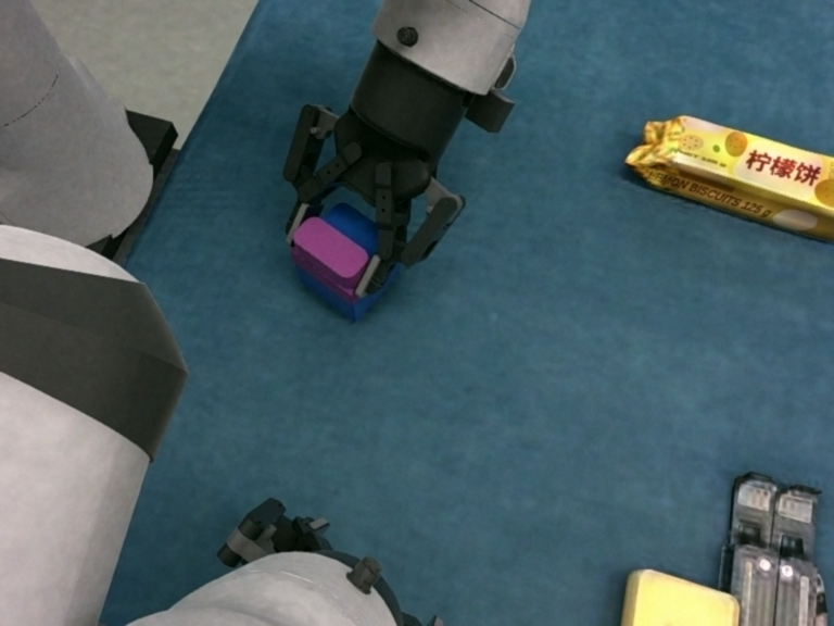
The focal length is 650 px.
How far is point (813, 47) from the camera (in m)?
0.68
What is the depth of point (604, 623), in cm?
46.7
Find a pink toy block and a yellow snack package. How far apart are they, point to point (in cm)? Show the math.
Pink toy block: pixel (323, 249), depth ≈ 48.6 cm
Yellow snack package: pixel (744, 163), depth ≈ 56.5 cm
Gap in the image plane ≈ 36.4 cm
Depth gap = 56.5 − 48.6 = 7.9 cm
Straight-line distance = √(gap in the image plane² + depth gap²) = √(36.4² + 7.9²) = 37.2 cm
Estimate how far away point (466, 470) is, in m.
0.51
